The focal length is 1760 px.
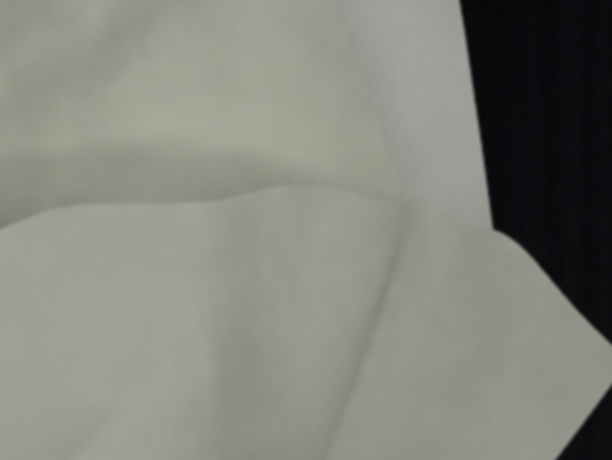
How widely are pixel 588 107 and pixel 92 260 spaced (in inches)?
60.98

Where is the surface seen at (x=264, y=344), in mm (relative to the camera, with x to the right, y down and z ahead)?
(-5, 15, 227)

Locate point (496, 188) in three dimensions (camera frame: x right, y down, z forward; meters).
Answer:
(0.171, -0.038, 1.587)

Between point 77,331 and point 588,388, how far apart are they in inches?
4.02

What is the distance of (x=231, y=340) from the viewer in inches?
8.69

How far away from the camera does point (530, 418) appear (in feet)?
0.903

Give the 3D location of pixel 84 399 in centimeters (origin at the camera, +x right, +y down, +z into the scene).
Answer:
(-2.6, 2.0, 20.9)

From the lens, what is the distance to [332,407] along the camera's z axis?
0.243 metres

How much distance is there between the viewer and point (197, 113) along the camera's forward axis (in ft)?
0.950

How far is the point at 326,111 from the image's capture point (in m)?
0.313

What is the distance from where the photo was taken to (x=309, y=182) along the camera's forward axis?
1.007ft

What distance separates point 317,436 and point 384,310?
20mm

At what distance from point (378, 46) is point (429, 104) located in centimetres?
1.7

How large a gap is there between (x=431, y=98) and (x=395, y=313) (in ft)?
0.323

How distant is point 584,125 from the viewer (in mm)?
1710

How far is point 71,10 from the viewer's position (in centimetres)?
26.5

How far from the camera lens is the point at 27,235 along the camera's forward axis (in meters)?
0.199
